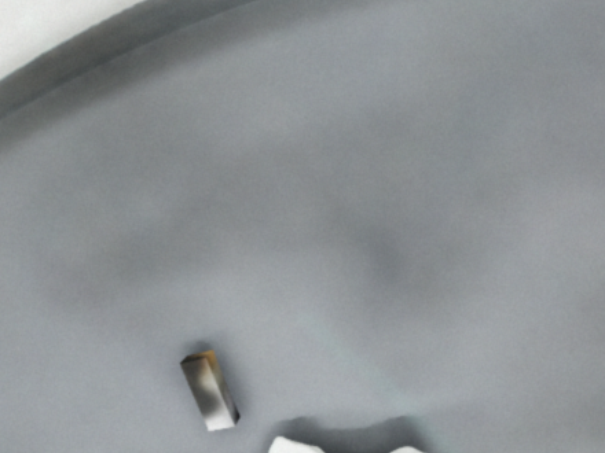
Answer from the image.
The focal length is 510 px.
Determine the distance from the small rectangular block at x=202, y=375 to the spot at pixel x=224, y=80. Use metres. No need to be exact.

Around 0.11 meters.

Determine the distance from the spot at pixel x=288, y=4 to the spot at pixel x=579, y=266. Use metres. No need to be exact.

Around 0.15 meters.

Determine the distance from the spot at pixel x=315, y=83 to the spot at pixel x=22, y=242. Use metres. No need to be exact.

Around 0.15 meters.

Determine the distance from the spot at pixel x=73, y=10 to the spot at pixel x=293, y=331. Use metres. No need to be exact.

Around 0.17 meters.

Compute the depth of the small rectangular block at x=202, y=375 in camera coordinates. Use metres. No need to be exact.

0.20 meters from the camera.

